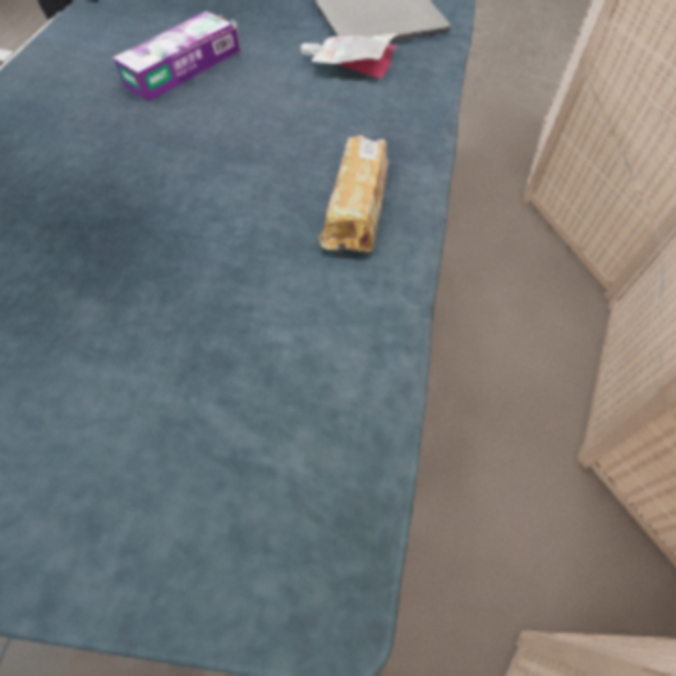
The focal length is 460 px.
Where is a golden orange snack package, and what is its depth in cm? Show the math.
Position in the image: (368, 171)
Edges: (334, 189), (380, 199)
Size in the image = sqrt((380 - 334)**2 + (199 - 189)**2) = 47 px
Physical size ~ 5.9 cm
Depth = focal length * physical size / size in the image = 460 * 5.9 / 47 = 57.7 cm
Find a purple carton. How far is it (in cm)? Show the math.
Position in the image: (153, 72)
Edges: (124, 82), (236, 26)
Size in the image = sqrt((236 - 124)**2 + (82 - 26)**2) = 125 px
Physical size ~ 19.9 cm
Depth = focal length * physical size / size in the image = 460 * 19.9 / 125 = 73.2 cm
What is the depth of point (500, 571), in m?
1.079
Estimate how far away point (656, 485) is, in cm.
102.7
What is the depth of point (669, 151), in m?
1.134
